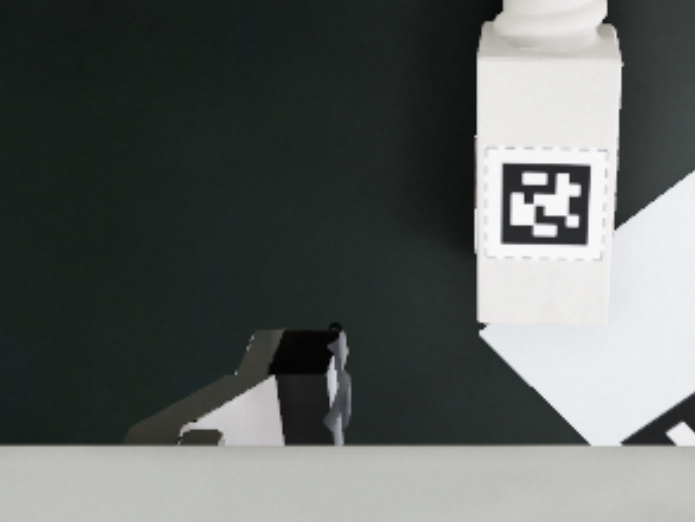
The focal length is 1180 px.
The distance between the lens and the white threaded block at (530, 53) is 24.5cm.
The z-distance from the camera to pixel (5, 24) is 28.9cm.
Pixel (79, 378) lies at roughly 33.2cm from the camera.
Straight-line distance, pixel (449, 188) to the white threaded block at (530, 53): 5.4cm.
In camera coordinates, pixel (13, 278) has a depth of 32.0cm.
Looking through the camera, pixel (449, 188) is about 29.0cm away.
